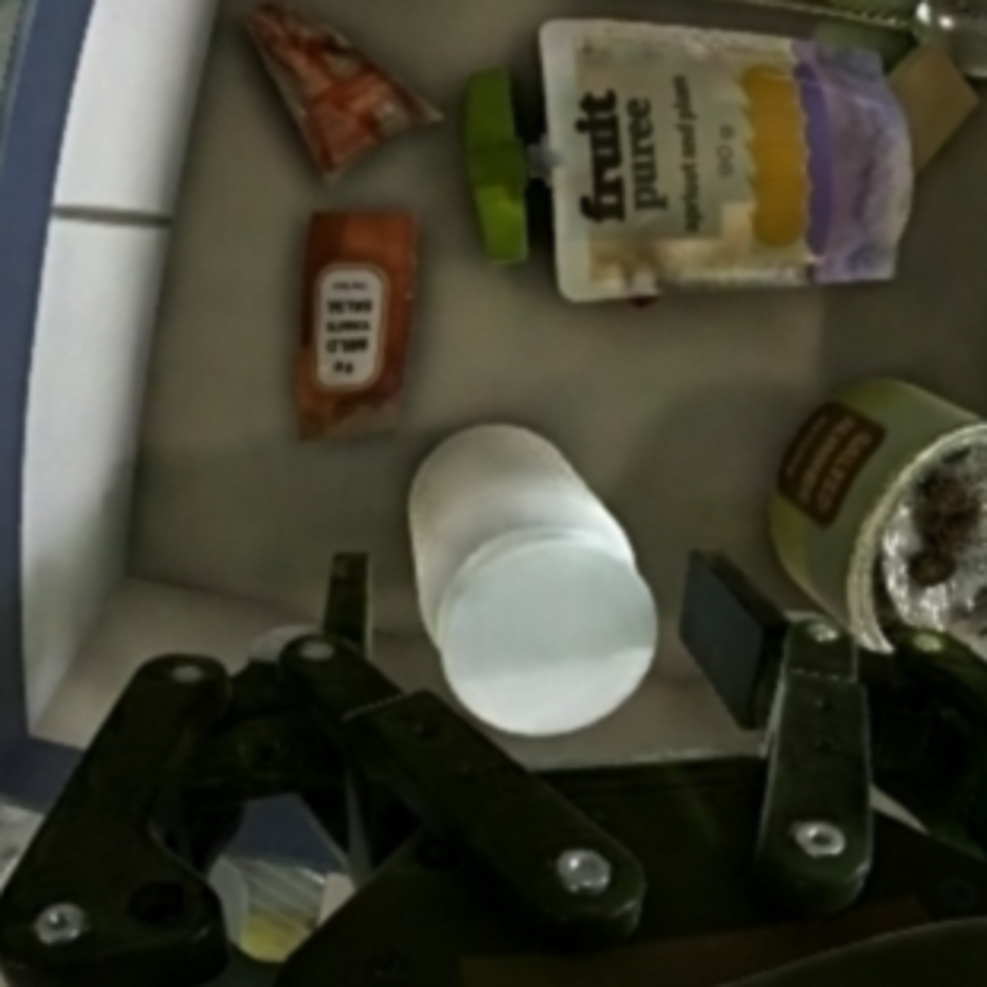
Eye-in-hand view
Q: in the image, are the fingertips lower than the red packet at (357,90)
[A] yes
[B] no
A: A
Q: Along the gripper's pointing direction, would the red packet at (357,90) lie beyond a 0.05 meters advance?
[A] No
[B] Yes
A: B
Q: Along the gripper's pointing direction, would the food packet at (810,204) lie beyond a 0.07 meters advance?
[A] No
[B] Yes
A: A
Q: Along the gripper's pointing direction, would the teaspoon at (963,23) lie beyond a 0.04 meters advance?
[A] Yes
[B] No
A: A
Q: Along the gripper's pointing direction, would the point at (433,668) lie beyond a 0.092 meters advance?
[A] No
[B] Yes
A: A
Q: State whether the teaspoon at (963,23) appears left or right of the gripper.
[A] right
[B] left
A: A
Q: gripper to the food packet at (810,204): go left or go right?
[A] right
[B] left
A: A
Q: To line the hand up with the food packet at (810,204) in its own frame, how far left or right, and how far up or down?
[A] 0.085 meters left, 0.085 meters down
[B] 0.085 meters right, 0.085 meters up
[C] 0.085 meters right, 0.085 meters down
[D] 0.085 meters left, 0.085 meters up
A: B
